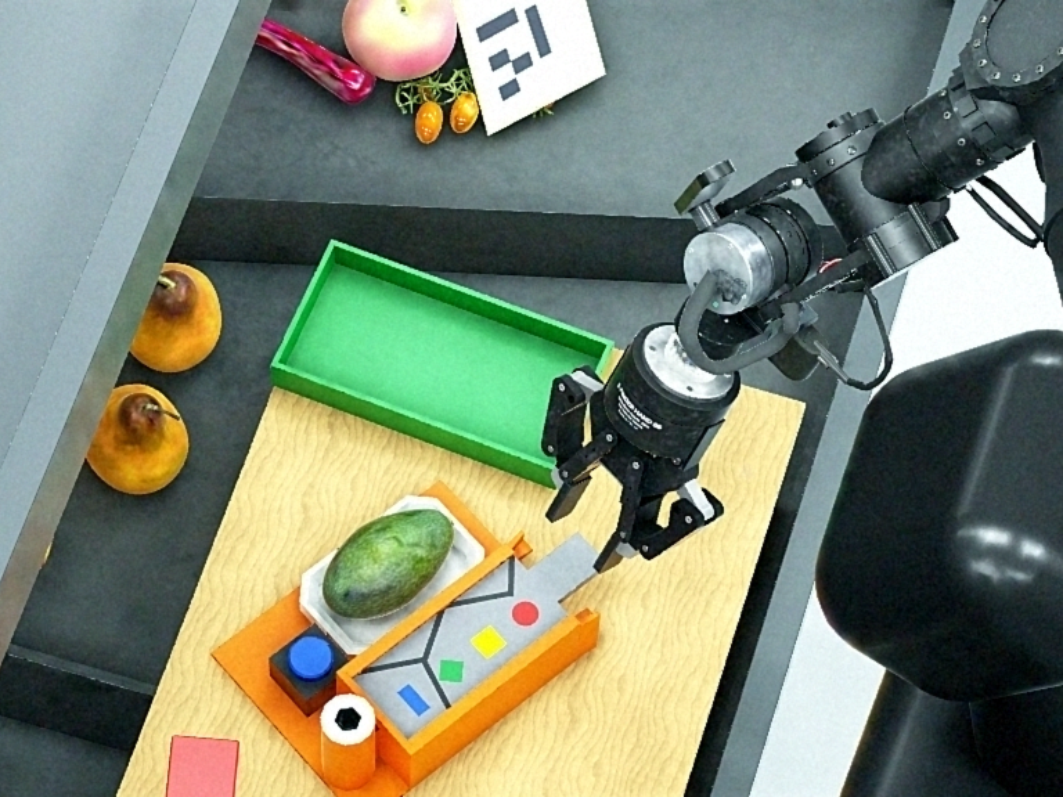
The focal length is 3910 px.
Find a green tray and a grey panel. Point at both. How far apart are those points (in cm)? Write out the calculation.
Green tray: pixel (397, 343), depth ≈ 272.3 cm
Grey panel: pixel (421, 681), depth ≈ 255.1 cm
Difference in the image plane ≈ 22.3 cm
Depth difference = 272.3 - 255.1 = 17.2 cm
Distance = √(difference in the image plane² + depth difference²) = √(22.3² + 17.2²) = 28.2 cm
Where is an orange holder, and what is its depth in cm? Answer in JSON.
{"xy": [301, 696], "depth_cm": 257.6}
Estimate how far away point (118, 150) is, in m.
2.279
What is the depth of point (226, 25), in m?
2.244
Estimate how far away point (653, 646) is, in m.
2.624
